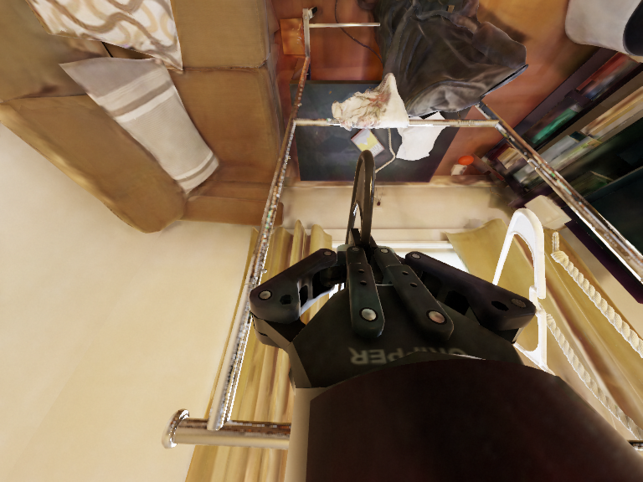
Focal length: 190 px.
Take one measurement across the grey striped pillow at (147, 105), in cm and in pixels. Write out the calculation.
Physical size: about 30.9 cm
Opposite edges: (123, 129), (172, 82)
Size in pixels = sqrt((172 - 123)^2 + (129 - 82)^2) = 68 px
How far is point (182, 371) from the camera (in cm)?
106.2
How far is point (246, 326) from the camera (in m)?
0.29
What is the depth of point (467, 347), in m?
0.07
